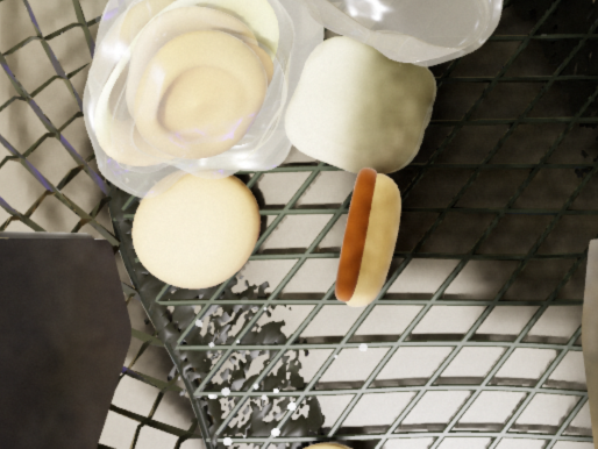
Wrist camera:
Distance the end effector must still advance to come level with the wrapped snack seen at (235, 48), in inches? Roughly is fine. Approximately 4 inches.
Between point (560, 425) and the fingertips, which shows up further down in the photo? Point (560, 425).
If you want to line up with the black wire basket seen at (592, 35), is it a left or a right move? Right.
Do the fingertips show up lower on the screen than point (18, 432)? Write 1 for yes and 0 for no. 0.
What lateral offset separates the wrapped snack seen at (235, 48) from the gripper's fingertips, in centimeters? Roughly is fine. Left by 3 centimeters.
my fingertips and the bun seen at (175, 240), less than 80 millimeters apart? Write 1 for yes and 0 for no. 0
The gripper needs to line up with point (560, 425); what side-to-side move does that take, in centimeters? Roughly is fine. Right by 3 centimeters.
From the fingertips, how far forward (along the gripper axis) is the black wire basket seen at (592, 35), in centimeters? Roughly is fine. Approximately 12 centimeters.
